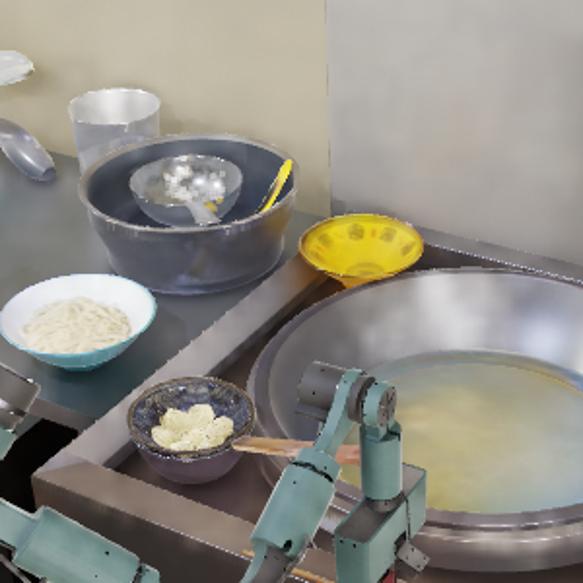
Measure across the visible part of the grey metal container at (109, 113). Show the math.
Actual size ≈ 17.7 cm
Edge pixels: (74, 138), (157, 97)
Size in the image = √((157 − 74)² + (138 − 97)²) = 93 px
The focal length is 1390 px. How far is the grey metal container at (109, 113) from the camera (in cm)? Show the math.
Depth = focal length × actual size ÷ size in the image = 1390 × 17.7 ÷ 93 = 264.5 cm
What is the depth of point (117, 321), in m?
2.198
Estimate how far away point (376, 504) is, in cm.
156.7
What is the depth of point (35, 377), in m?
2.162
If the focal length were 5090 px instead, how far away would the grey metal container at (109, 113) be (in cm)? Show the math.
Depth = focal length × actual size ÷ size in the image = 5090 × 17.7 ÷ 93 = 968.7 cm
